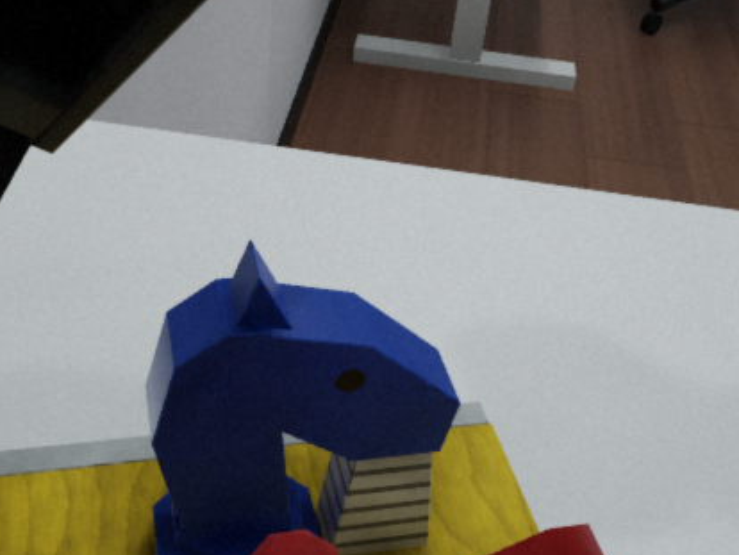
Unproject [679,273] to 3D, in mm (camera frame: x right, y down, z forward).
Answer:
(171, -2, 580)

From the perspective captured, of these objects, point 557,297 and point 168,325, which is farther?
point 557,297

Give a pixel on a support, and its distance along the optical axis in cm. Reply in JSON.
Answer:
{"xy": [348, 504], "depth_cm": 18.9}

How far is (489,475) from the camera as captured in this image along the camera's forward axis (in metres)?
0.218

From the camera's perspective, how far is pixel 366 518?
0.192 m

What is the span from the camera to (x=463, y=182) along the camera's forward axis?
2.077 feet

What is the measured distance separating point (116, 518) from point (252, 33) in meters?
1.398

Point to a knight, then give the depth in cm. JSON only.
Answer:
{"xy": [247, 329], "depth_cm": 15.7}

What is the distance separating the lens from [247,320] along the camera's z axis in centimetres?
15.7

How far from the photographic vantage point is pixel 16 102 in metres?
0.097

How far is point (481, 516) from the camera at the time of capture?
20.9 centimetres

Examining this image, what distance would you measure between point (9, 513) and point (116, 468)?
22 millimetres

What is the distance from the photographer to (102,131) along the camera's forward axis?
25.28 inches

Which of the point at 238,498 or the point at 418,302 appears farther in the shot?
the point at 418,302

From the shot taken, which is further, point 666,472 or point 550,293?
point 550,293

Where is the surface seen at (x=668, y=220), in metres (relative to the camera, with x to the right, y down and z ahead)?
(0.176, -0.034, 0.621)

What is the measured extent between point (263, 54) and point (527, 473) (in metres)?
1.299

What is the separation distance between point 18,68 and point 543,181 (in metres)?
1.996

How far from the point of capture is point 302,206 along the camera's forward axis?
1.962ft
